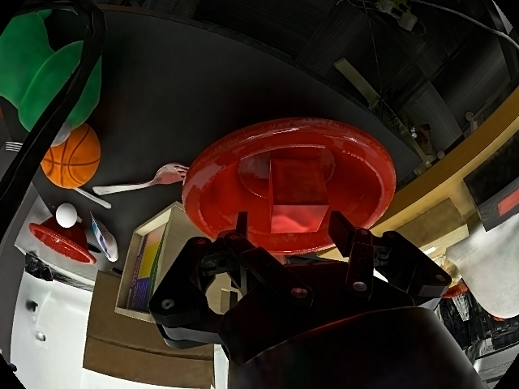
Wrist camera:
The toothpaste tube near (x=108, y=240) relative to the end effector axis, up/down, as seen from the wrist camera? 91 millimetres down
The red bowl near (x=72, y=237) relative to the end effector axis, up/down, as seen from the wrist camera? 93 millimetres down
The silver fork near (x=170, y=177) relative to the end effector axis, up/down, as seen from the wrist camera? 27 millimetres up
